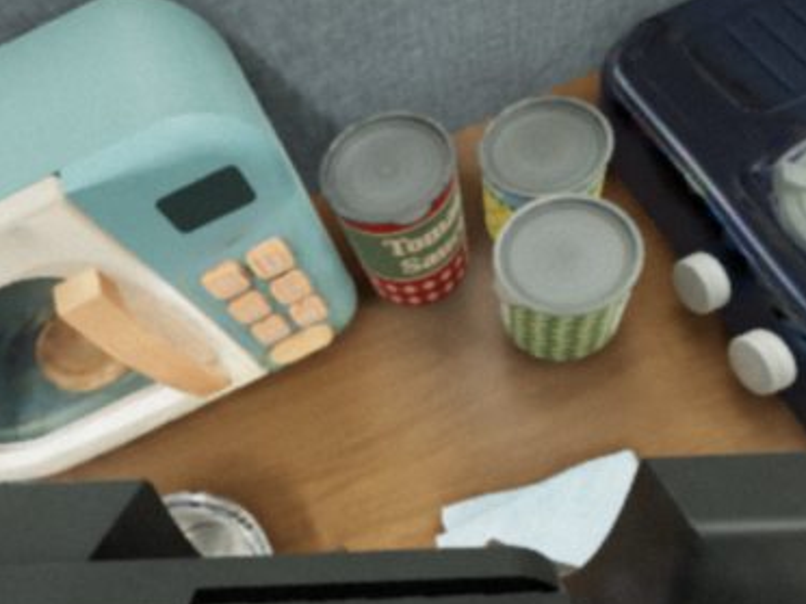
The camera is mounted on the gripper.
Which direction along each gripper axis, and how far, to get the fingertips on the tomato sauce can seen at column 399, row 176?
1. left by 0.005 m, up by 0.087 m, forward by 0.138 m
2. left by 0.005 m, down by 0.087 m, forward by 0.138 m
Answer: 1
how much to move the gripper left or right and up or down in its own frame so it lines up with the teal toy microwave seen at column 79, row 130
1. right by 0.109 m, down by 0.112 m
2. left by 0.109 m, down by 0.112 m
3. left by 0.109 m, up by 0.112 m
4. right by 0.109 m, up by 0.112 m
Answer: 3
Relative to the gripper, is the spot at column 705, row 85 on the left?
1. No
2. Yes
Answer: 1
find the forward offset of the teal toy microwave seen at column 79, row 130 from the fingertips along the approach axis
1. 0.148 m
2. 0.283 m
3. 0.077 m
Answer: 3
